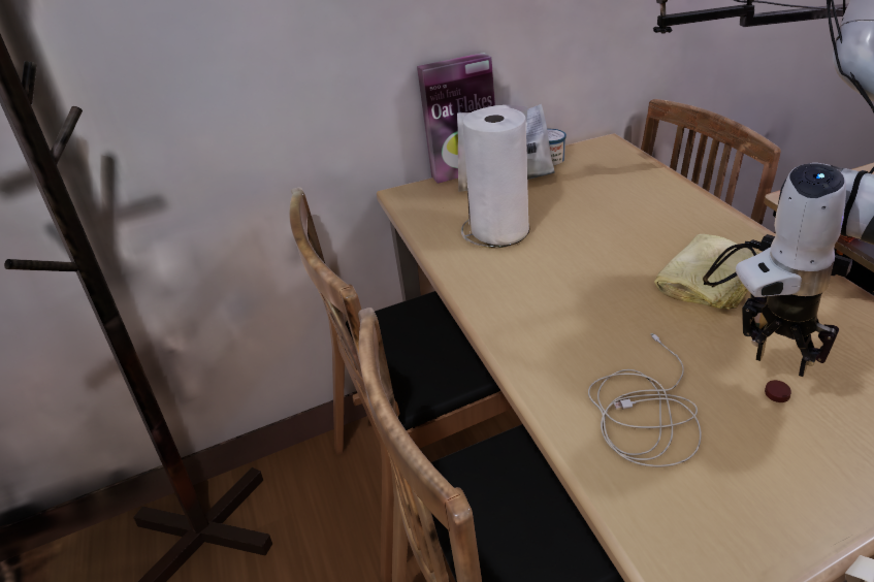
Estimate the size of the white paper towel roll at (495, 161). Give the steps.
True span: about 31.2 cm
Edge pixels: (494, 106), (497, 245)
Apparent span = sqrt((497 - 494)^2 + (245 - 106)^2) = 139 px
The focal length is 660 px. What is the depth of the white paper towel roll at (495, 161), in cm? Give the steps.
Depth = focal length * true span / apparent span = 660 * 31.2 / 139 = 148.1 cm
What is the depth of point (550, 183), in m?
1.780
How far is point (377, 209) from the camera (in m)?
1.800
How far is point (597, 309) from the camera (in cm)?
131.3
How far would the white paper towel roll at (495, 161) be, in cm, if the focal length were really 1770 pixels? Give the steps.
Depth = focal length * true span / apparent span = 1770 * 31.2 / 139 = 397.3 cm
